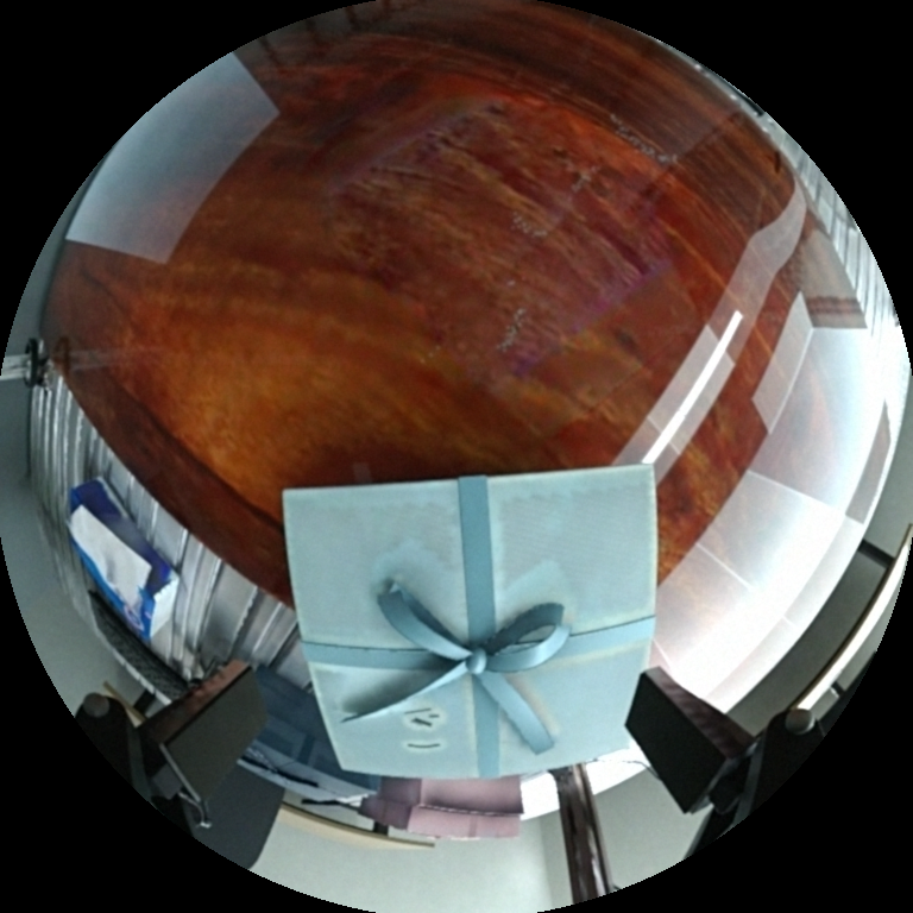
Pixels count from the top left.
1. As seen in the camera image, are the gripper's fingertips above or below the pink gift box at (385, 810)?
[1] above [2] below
1
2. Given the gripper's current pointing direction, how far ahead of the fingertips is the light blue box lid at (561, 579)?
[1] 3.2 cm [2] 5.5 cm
1
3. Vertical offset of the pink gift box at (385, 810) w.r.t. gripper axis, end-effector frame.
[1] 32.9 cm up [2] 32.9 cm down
2
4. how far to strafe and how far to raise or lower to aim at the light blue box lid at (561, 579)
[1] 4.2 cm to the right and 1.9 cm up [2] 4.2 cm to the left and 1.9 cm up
1
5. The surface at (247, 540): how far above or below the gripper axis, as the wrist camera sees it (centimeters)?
1.1 cm up
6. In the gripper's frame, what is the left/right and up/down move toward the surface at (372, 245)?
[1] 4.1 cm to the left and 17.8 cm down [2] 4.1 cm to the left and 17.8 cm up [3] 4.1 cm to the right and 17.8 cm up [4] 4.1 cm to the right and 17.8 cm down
2
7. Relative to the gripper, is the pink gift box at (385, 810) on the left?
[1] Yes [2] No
1
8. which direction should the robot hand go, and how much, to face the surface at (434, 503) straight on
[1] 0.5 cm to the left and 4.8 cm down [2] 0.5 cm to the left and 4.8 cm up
2
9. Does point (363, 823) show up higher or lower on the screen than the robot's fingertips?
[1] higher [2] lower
2
